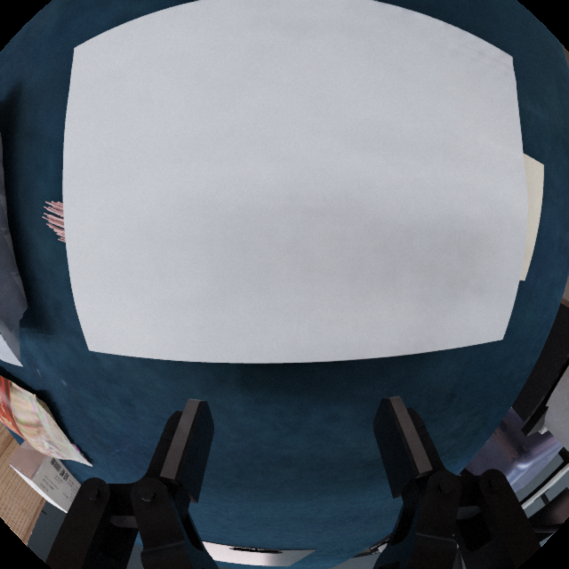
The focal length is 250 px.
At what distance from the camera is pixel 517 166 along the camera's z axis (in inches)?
2.83

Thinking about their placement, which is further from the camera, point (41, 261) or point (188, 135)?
point (41, 261)

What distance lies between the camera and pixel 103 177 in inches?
2.93

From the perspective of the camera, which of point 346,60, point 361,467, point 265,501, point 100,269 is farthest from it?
point 265,501

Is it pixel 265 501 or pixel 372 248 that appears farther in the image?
pixel 265 501

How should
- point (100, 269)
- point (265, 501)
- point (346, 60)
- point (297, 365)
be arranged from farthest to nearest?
point (265, 501) → point (297, 365) → point (100, 269) → point (346, 60)

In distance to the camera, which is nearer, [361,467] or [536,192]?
[536,192]

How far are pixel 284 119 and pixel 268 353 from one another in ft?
0.277

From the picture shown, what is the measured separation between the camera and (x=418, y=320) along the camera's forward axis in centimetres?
9.1

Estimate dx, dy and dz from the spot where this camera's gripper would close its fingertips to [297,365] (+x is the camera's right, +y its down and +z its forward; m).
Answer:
(0.002, -0.013, 0.028)

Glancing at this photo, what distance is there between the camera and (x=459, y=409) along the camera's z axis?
0.141 meters

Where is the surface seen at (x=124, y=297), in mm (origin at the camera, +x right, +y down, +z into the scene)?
(-64, 5, 87)

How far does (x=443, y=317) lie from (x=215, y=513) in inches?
12.40

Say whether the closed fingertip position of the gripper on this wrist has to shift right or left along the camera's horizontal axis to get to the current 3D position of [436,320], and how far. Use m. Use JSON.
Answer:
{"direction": "right", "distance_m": 0.059}

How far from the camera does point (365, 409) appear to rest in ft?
0.439

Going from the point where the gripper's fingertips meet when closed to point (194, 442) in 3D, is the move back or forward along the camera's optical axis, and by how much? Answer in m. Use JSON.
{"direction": "back", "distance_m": 0.022}

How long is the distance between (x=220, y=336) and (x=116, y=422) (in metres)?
0.146

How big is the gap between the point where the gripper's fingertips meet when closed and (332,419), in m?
0.057

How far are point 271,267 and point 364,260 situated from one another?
0.104 feet

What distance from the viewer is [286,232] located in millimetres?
81

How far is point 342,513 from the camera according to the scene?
7.99 inches

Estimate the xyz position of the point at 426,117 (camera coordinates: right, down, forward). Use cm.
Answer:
(5.3, -6.2, 6.9)

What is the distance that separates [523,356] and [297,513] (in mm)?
269

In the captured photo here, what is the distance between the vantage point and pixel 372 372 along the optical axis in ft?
0.406

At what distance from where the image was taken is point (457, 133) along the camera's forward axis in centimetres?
7.0

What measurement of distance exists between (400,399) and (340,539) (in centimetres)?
42.0

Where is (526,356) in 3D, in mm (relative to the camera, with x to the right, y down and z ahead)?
(191, 57, 128)
